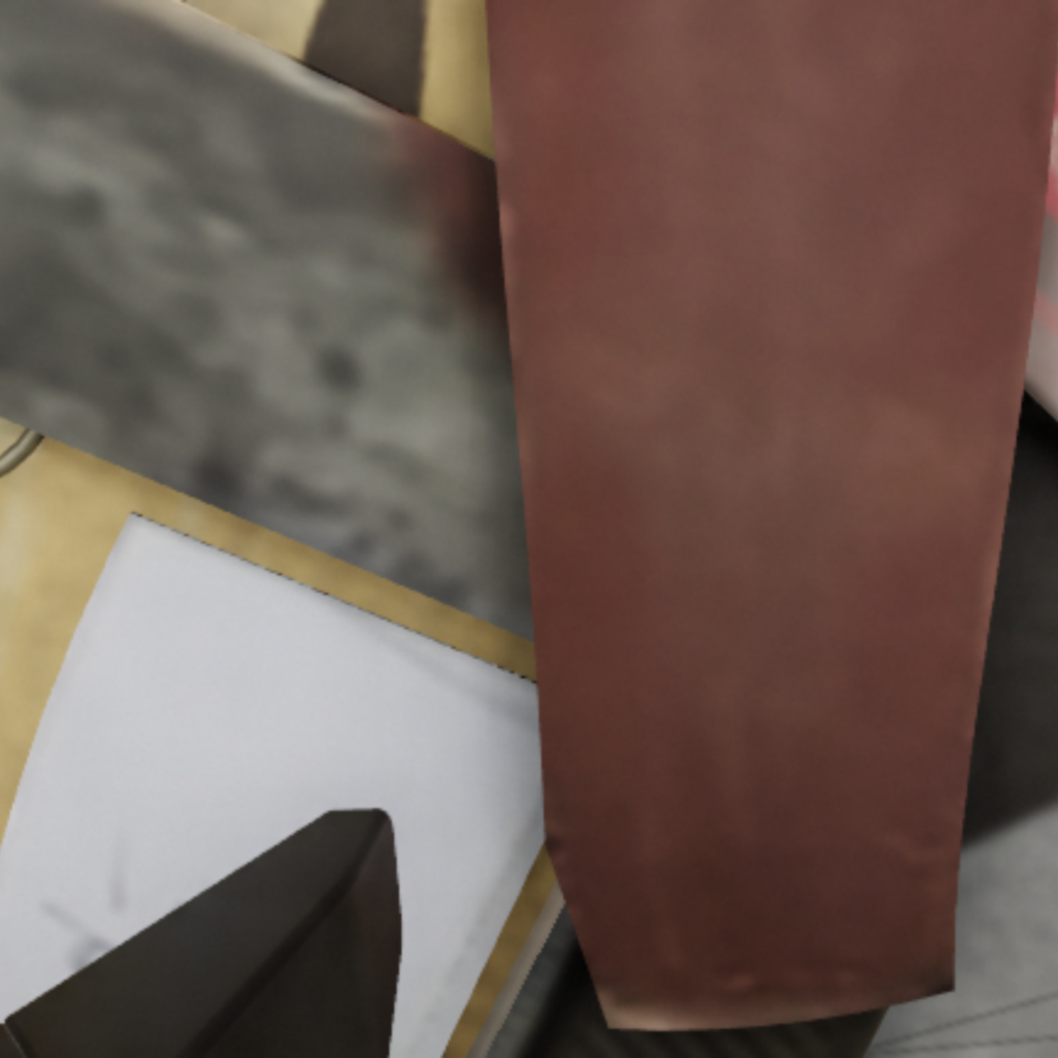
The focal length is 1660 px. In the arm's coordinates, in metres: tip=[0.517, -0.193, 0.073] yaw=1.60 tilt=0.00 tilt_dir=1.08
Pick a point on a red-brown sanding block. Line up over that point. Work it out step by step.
Red-brown sanding block: at (806, 363)
Where the gripper would land: (769, 749)
Gap right in the image ~ 0.003 m
Gap up in the image ~ 0.031 m
Image right, in the arm's axes = (cos(yaw), sin(yaw)) = (cos(1.60), sin(1.60)) = (-0.029, 1.000)
Image up, in the arm's axes = (-sin(yaw), cos(yaw)) = (-1.000, -0.029)
Move = gap right * image right + gap up * image up = 0.003 * (-0.029, 1.000) + 0.031 * (-1.000, -0.029) = (-0.031, 0.002) m
Goal = tip + move = (0.517, -0.193) + (-0.031, 0.002) = (0.486, -0.191) m
Length of the move = sqrt((-0.031)**2 + 0.002**2) = 0.031 m
Lined up to begin with (within 0.02 m)? 0.031 >= 0.02, so no
